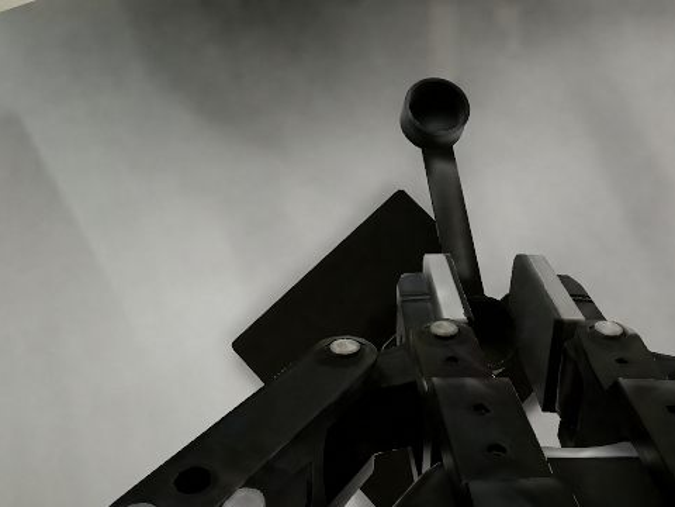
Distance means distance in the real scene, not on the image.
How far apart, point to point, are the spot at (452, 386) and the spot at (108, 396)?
15.0 cm.

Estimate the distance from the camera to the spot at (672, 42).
24.2 cm.

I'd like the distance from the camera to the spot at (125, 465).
21.4 cm.

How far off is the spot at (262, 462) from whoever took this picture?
9.2 cm.

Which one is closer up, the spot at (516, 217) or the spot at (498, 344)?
The spot at (498, 344).

